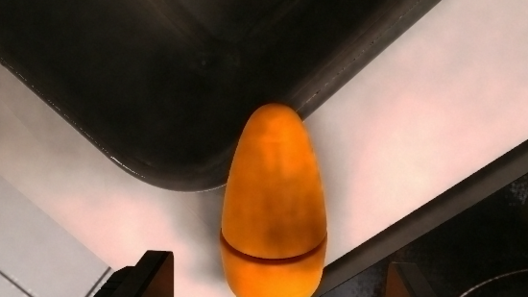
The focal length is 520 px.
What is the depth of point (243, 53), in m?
0.235
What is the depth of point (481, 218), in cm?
18.1
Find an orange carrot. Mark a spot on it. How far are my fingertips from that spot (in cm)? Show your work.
Where the fingertips would meet: pixel (280, 290), depth: about 15.0 cm
Orange carrot: pixel (259, 176), depth: about 15.8 cm
Forward = object depth - fingertip depth = 15.8 - 15.0 = 0.8 cm
Right of the fingertips: about -0.6 cm
Down from the fingertips: about -3.3 cm
Straight-line distance = sqrt(forward^2 + right^2 + down^2) = sqrt(0.8^2 + (-0.6)^2 + (-3.3)^2) = 3.4 cm
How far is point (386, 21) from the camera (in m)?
0.153
